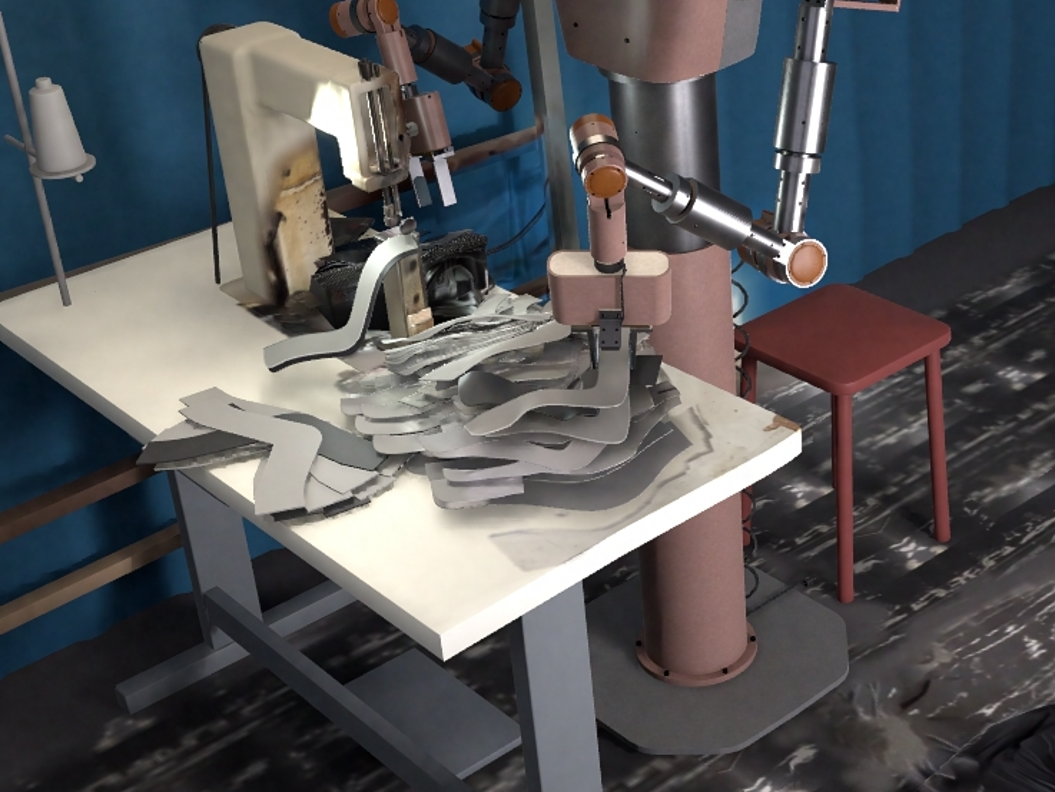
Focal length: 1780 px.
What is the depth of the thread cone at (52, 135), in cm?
241.8
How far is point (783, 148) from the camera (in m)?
2.216
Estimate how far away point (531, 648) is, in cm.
224.8
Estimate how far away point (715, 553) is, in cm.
289.7
